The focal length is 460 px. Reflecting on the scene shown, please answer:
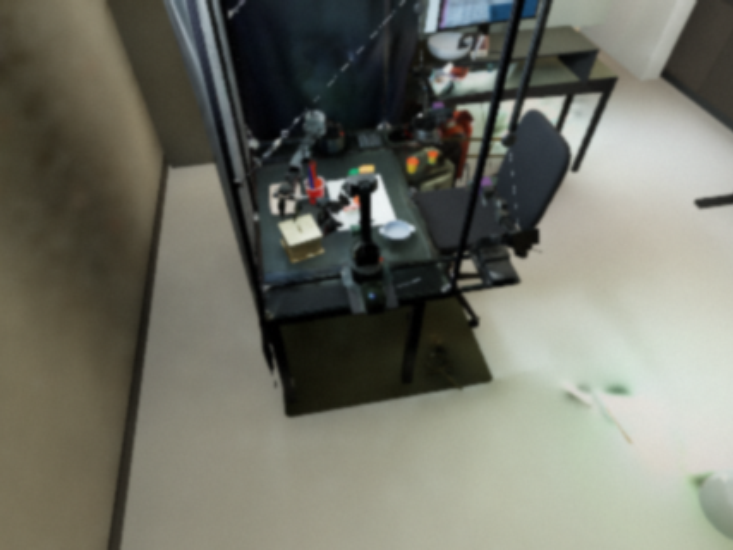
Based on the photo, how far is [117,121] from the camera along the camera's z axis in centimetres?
267.9

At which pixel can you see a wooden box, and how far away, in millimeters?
(301, 236), 1932 millimeters

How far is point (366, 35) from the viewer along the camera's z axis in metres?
2.249

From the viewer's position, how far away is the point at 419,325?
6.756ft

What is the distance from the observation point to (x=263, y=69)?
2.261 m

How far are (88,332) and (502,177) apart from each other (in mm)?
2116

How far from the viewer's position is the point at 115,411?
6.886 feet

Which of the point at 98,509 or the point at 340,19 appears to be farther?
the point at 340,19

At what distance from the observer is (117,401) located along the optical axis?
6.997ft

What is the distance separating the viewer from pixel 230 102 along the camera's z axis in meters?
1.725

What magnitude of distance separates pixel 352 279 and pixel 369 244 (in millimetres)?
179

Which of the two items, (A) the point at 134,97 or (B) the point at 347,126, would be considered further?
(A) the point at 134,97

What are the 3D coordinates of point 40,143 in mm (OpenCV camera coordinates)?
(-1277, -516, 1774)

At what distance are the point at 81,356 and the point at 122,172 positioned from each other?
1.238m

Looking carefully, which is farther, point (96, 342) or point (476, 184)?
point (96, 342)

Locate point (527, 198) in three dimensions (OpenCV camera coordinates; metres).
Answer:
(0.774, -0.368, 2.259)

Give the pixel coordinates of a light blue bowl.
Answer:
(395, 231)

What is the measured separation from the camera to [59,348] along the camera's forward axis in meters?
1.698

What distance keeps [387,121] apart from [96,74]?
1601 millimetres
